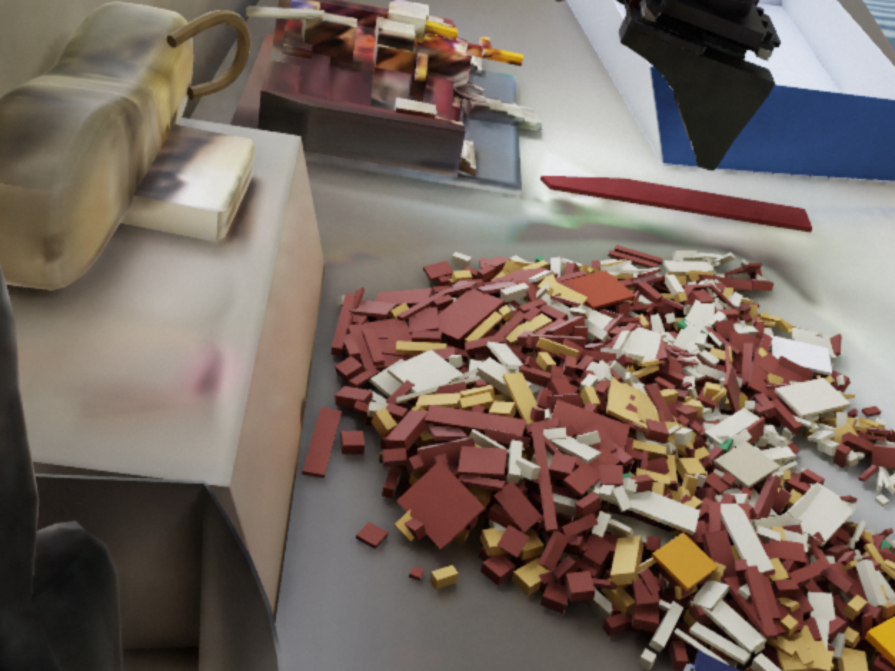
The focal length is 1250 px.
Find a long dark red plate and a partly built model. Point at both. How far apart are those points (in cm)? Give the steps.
Long dark red plate: at (658, 190), depth ≈ 87.7 cm
Partly built model: at (421, 118), depth ≈ 82.8 cm
Offset across the image ≈ 17.1 cm
Depth offset = 87.7 - 82.8 = 4.9 cm
Straight-line distance = √(offset across the image² + depth offset²) = √(17.1² + 4.9²) = 17.8 cm
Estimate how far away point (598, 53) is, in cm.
108.5
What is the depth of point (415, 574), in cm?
53.5
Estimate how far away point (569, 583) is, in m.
0.53
